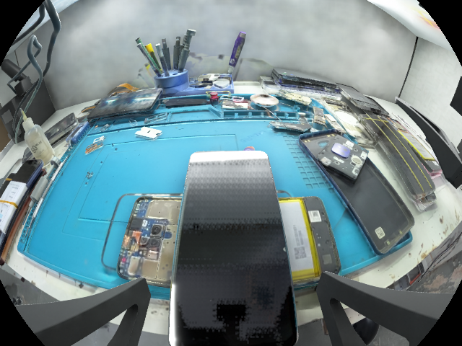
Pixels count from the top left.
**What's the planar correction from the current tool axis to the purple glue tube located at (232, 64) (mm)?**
right by 2mm / up by 246mm

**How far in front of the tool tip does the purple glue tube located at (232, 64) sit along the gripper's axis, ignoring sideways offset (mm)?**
around 275mm

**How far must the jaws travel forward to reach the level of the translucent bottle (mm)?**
around 94mm

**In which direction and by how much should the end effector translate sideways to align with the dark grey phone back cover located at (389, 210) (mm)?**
right by 170mm

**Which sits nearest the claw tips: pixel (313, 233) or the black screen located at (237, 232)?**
the black screen located at (237, 232)

